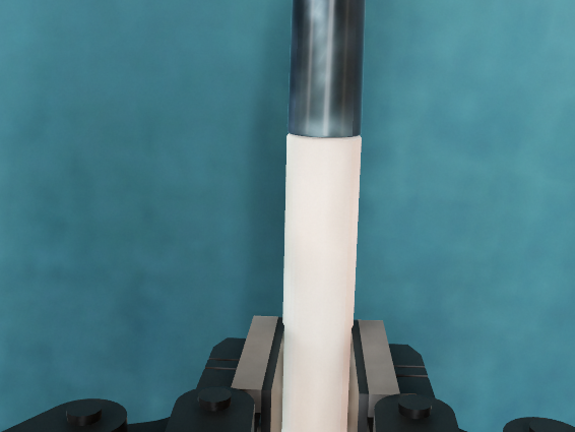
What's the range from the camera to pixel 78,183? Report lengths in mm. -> Roughly 216 mm.
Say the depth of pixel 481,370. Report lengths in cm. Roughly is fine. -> It's about 22 cm away.
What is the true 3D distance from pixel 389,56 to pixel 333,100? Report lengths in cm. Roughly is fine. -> Best guess: 7 cm.
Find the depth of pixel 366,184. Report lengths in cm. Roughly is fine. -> I'd say 21 cm.
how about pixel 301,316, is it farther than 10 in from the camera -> no
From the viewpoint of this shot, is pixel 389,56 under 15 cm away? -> no
